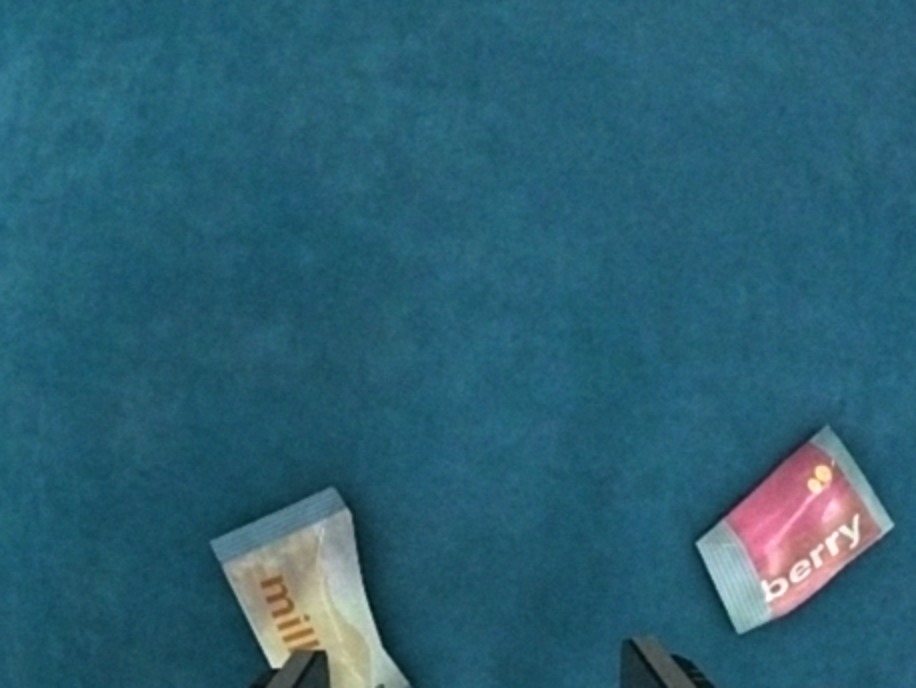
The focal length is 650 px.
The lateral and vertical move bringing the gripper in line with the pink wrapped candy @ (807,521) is 10 cm right and 3 cm up.
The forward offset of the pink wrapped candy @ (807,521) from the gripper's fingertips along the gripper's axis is 3 cm.
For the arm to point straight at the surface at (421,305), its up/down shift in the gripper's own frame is 9 cm up.
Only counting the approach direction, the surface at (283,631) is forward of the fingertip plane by 3 cm.
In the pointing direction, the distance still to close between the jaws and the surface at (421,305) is 4 cm.
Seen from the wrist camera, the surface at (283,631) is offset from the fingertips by 5 cm left.
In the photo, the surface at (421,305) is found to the left of the gripper.
